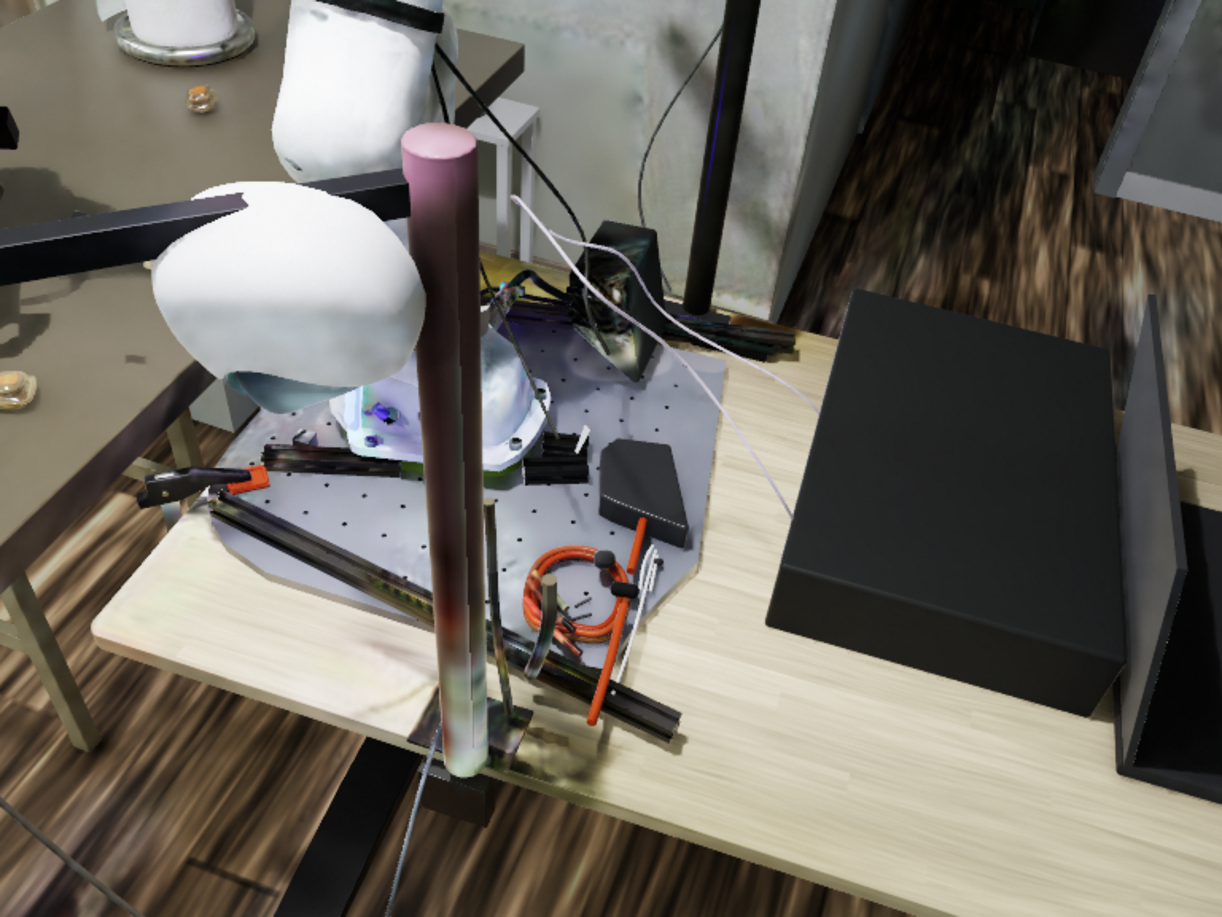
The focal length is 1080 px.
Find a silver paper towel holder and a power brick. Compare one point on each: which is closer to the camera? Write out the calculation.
Silver paper towel holder: pixel (129, 39), depth ≈ 144.0 cm
Power brick: pixel (637, 470), depth ≈ 106.7 cm
Depths: 106.7 < 144.0
Answer: power brick
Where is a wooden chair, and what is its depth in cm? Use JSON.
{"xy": [38, 640], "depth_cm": 150.5}
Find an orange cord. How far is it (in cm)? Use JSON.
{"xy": [622, 599], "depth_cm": 97.2}
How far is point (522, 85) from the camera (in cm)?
231.0
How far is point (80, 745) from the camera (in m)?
1.693
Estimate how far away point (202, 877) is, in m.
1.579
